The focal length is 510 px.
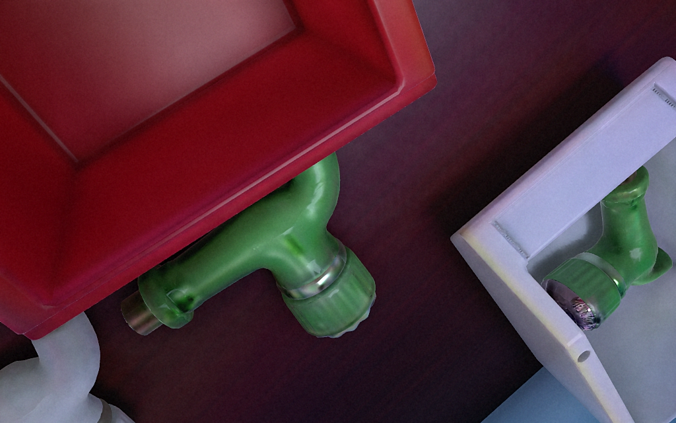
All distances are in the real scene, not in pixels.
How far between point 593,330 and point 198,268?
274mm

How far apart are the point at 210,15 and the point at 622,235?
0.801ft

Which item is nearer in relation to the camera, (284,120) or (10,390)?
(284,120)

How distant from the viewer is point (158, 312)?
0.195 m

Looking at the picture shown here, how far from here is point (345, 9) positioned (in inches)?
5.20

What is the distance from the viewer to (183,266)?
0.199 meters

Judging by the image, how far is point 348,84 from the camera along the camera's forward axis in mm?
140

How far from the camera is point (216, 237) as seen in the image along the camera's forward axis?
0.654 feet

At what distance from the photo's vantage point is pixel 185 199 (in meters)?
0.132

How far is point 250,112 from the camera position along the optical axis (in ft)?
0.508

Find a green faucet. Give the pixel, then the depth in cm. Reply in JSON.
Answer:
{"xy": [334, 303], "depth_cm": 20.9}

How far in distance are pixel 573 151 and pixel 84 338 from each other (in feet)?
0.714

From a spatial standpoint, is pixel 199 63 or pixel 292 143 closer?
pixel 292 143

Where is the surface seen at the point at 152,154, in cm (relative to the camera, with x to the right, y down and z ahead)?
(-6.0, -1.8, 16.3)

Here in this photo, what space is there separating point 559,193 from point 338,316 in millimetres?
111

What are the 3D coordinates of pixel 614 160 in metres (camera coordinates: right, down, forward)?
(0.121, -0.022, 0.221)

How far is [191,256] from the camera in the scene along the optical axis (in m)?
0.200

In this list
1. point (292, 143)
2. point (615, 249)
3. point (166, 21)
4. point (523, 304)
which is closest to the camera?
point (292, 143)
